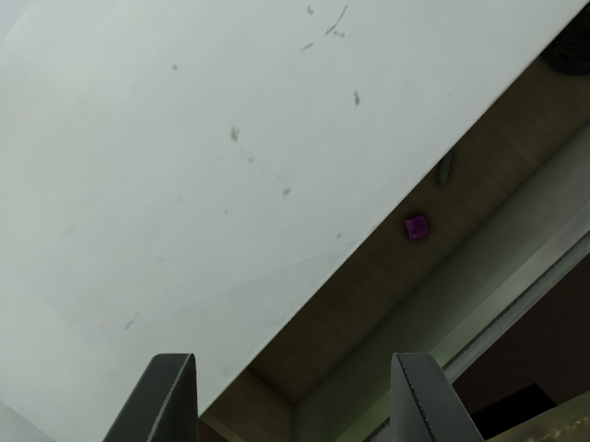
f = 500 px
Tell me if pixel (312, 43) is farther away than the small purple block at pixel (416, 223). Write 1 for yes and 0 for no. -> 0
Range to the dark grey pen at pixel (442, 172)? Tell me briefly. -> Maybe 20.6 inches.
How far is pixel (437, 156) to the small purple block at pixel (416, 223)? Tell me briefly. -> Around 9.7 inches.
Report the depth value at pixel (32, 172). Tell me briefly. -> Depth: 11.6 inches.
I wonder if pixel (437, 156) is further away from the camera than pixel (498, 241). Write 1 for yes and 0 for no. -> 0
Next, the distance between the dark grey pen at pixel (442, 172) and pixel (541, 185). Tell me briefly. -> That's roughly 3.8 inches.
